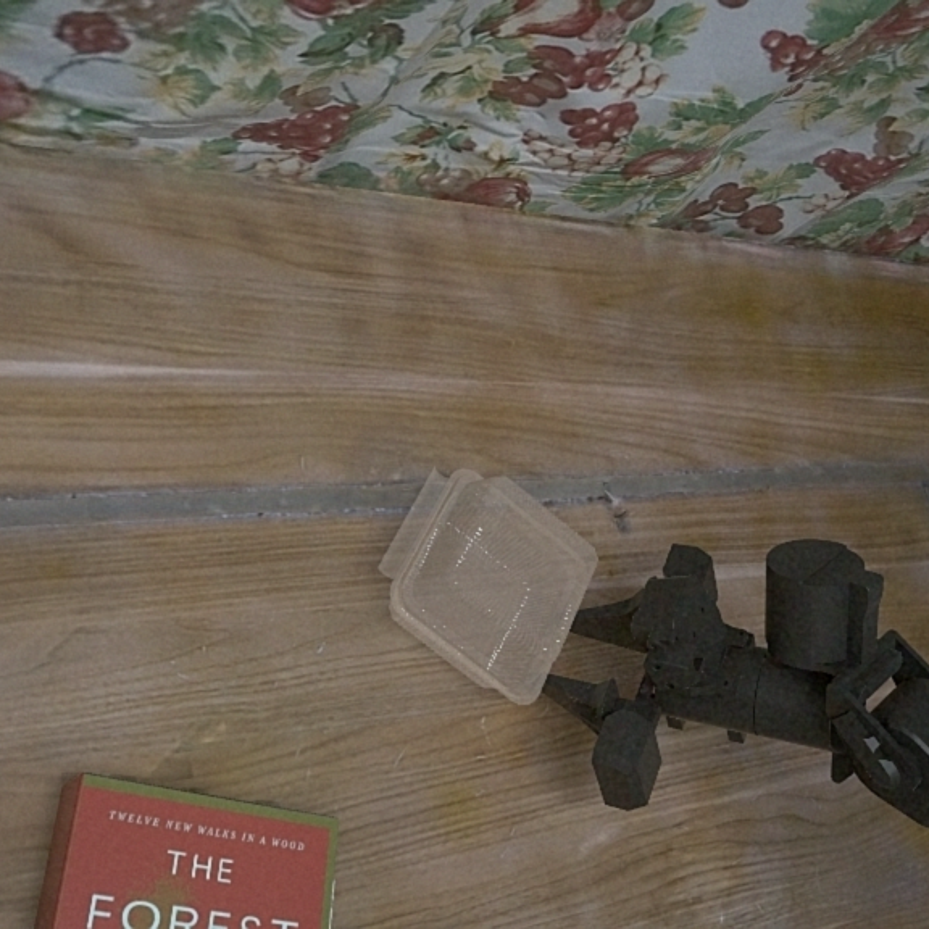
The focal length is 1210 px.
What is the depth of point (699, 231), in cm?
124.5
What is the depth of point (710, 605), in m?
0.77
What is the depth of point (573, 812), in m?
0.85
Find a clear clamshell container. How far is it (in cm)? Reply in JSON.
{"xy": [481, 534], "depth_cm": 79.5}
